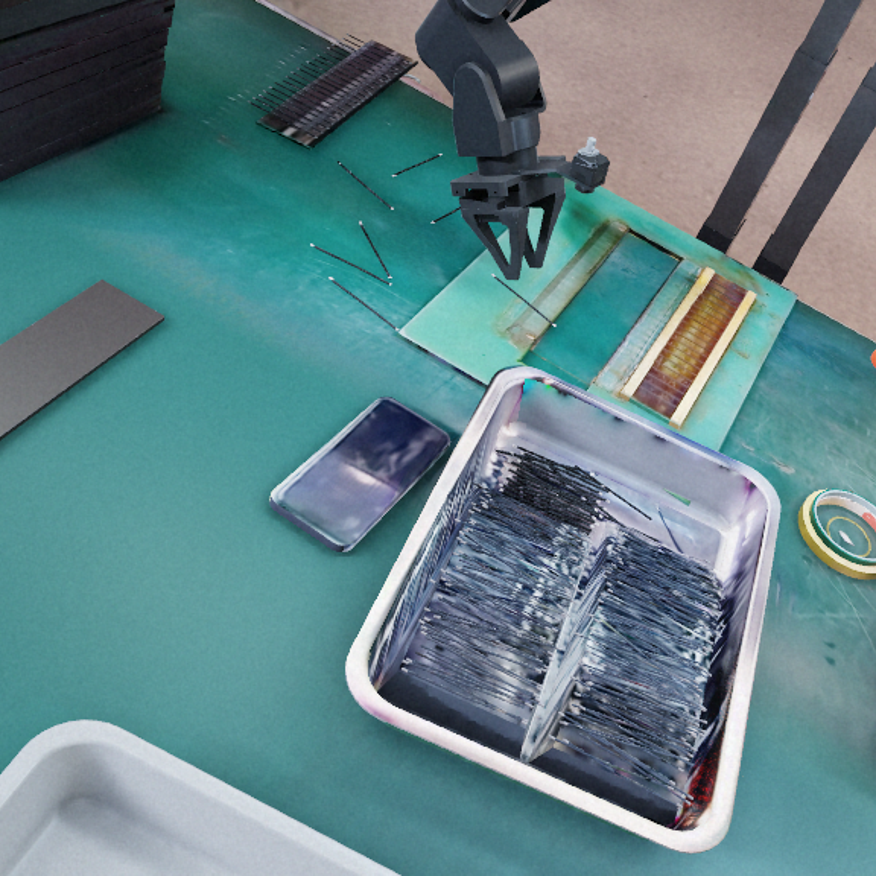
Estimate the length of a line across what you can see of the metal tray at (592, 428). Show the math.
Physical span ≈ 26.3 cm
Opposite edges: (415, 525), (752, 681)
Apparent span = √((752 − 415)² + (681 − 525)²) = 371 px
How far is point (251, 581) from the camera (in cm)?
77.0
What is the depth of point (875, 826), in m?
0.797
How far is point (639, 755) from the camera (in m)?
0.730
